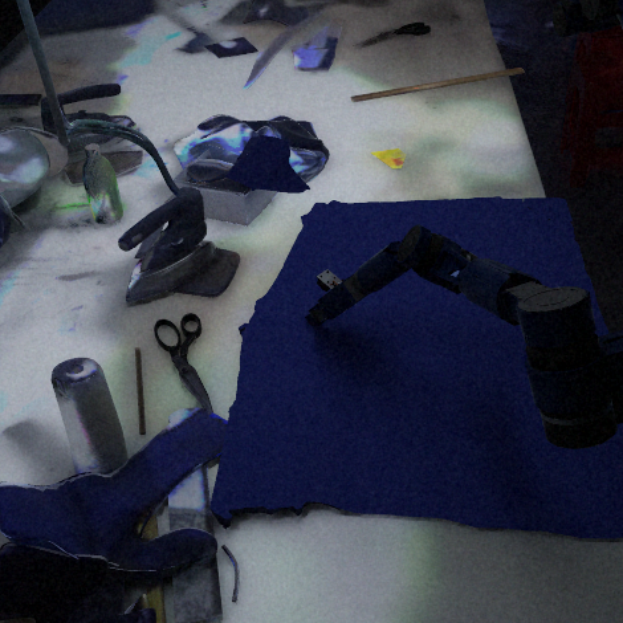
the blue fabric strip at (113,534) or the black scissors at (186,369) nearer to camera
a) the black scissors
b) the blue fabric strip
b) the blue fabric strip
Is the surface at (183,19) or the surface at (446,426) the nearer one?
a) the surface at (446,426)
b) the surface at (183,19)
a) the surface at (446,426)
What is the depth value of the surface at (259,256)?
a) 3.8 ft
b) 5.6 ft
c) 8.2 ft
b) 5.6 ft
Which is the closer of the two, the surface at (249,240) or the surface at (251,514)?
a) the surface at (249,240)
b) the surface at (251,514)
b) the surface at (251,514)
Find the depth of the surface at (363,427).
a) 6.9 ft
b) 4.3 ft
b) 4.3 ft
Roughly how far is the surface at (363,427) from the black scissors at (186,369) in the actual scene?
a) 1.0 ft
b) 3.1 ft
c) 1.8 ft
d) 5.2 ft
a) 1.0 ft
For the log: distance between the blue fabric strip at (113,534) and the surface at (183,19)?
a) 7.2 ft
b) 5.0 ft
c) 10.3 ft
a) 7.2 ft
